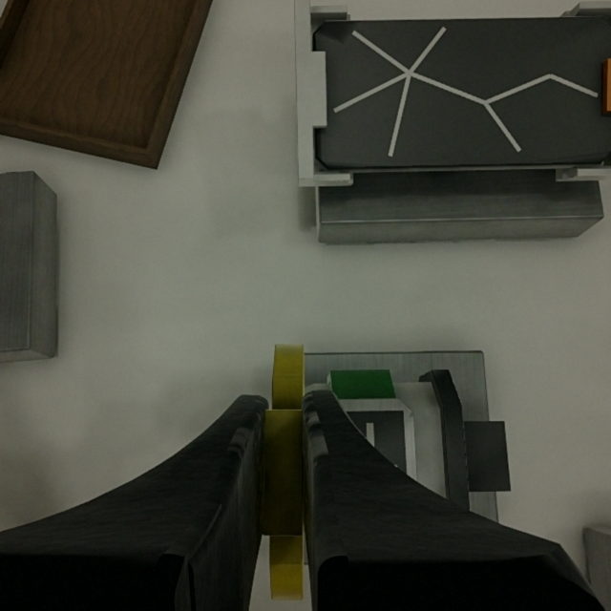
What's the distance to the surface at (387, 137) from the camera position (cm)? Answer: 22.3 centimetres
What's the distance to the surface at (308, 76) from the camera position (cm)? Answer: 21.5 centimetres
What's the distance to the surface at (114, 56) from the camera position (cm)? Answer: 29.6 centimetres
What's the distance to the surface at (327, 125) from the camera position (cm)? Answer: 22.2 centimetres
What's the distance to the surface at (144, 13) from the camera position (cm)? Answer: 30.3 centimetres
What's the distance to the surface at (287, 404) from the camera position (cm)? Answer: 12.5 centimetres
